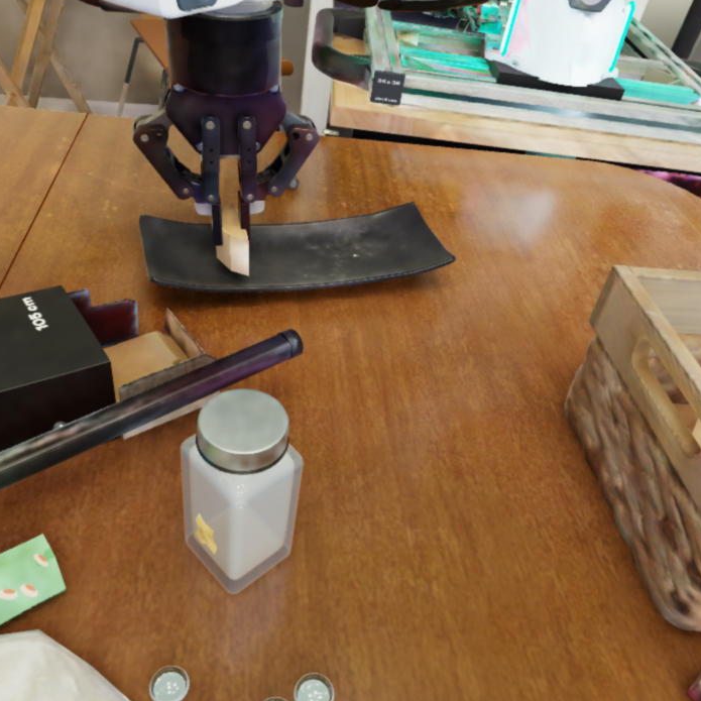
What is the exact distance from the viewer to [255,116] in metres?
0.46

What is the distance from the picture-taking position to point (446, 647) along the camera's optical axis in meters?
0.34

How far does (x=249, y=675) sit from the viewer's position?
12.21 inches

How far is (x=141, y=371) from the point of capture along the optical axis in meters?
0.45

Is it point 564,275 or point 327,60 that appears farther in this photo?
point 327,60

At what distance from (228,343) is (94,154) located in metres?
0.33

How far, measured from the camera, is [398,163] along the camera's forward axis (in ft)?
2.55

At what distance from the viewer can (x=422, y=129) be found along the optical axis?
33.22 inches

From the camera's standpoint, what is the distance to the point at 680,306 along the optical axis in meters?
0.43

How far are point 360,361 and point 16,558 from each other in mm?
263

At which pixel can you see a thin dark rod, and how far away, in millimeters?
(84, 432), 341 millimeters

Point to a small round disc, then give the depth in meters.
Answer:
(171, 677), 0.297 meters

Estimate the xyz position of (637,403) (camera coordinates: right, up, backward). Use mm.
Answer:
(172, -32, -387)

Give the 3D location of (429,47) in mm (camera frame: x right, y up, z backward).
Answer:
(119, 457, -991)

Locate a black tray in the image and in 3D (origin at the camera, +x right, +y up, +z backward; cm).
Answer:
(189,260), at (-13.3, 7.4, -53.7)

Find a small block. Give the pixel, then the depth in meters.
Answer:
(235, 257), 0.518 meters

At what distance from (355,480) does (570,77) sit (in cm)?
67.3

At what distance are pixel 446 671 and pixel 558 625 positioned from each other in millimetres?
72

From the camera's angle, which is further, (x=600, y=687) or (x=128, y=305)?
(x=128, y=305)

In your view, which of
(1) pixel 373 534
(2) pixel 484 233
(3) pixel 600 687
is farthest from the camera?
(2) pixel 484 233

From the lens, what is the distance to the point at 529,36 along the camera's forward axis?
2.753 ft
